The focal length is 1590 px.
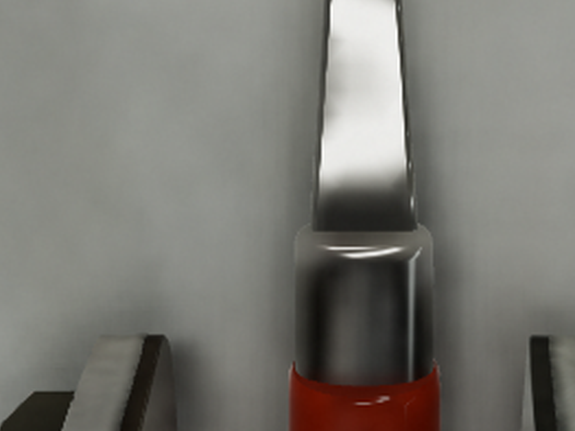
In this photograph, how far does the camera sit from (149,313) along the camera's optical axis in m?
0.153

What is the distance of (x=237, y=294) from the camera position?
0.151 m

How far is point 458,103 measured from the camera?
0.461 feet

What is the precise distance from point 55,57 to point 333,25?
0.082 feet

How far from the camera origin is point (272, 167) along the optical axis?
0.145 meters

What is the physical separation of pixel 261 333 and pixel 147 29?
0.106 feet

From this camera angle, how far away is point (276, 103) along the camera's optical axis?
0.142 m

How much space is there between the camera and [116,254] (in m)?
0.150

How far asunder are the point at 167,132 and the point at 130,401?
0.080 ft

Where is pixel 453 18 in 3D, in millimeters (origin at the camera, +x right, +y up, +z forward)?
(14, 17, 137)

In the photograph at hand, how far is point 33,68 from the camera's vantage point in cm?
14.1

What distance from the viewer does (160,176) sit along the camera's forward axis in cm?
14.6

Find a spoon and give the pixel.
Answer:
[350, 340]

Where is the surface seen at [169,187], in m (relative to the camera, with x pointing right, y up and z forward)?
(-0.011, 0.003, 0.146)
